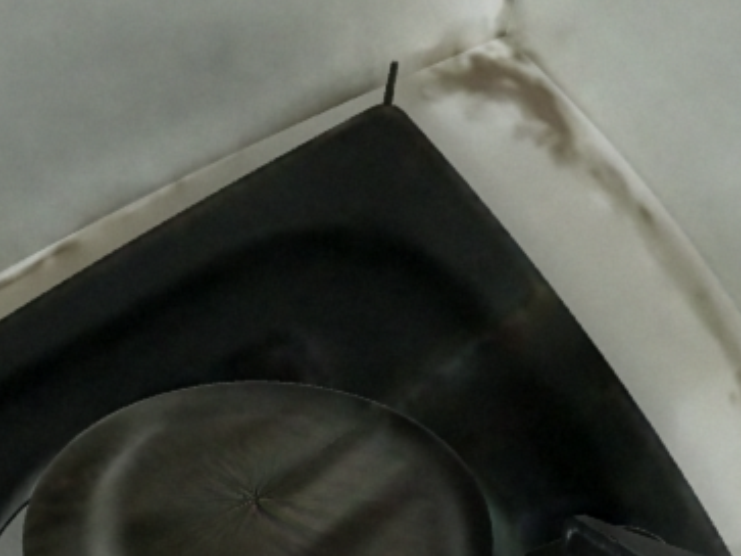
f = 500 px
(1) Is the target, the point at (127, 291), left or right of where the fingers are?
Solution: Left.
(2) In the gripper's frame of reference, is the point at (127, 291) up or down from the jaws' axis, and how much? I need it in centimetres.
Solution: 3.4 cm up.
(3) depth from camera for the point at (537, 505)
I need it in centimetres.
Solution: 9.0 cm.
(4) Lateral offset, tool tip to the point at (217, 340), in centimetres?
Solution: 1.5 cm left.
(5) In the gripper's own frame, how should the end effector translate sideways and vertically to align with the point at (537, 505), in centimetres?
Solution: 5.7 cm right; 1.3 cm down.
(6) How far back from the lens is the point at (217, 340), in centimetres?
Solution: 11.6 cm.
